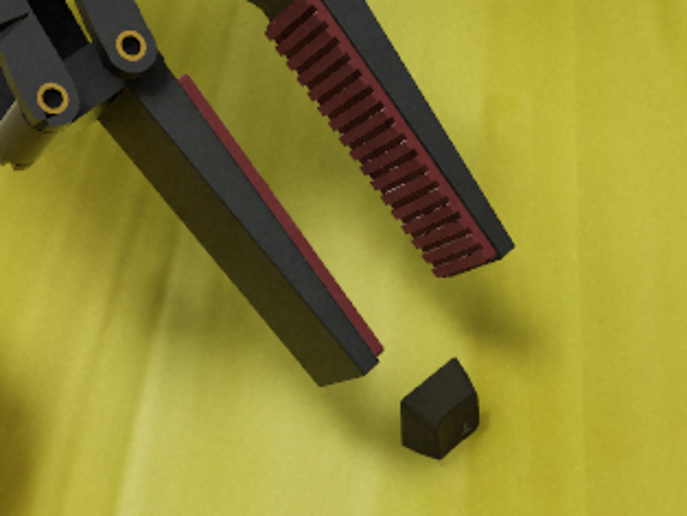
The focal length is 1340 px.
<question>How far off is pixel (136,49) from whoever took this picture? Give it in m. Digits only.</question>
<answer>0.261</answer>
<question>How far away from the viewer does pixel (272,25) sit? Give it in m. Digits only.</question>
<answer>0.299</answer>
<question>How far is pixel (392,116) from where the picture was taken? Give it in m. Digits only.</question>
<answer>0.289</answer>
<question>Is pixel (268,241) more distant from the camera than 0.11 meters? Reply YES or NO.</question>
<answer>YES</answer>
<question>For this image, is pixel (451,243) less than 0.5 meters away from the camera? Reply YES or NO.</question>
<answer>YES</answer>
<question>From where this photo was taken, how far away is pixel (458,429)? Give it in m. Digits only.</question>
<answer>0.306</answer>
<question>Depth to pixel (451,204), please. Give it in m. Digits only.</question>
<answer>0.291</answer>
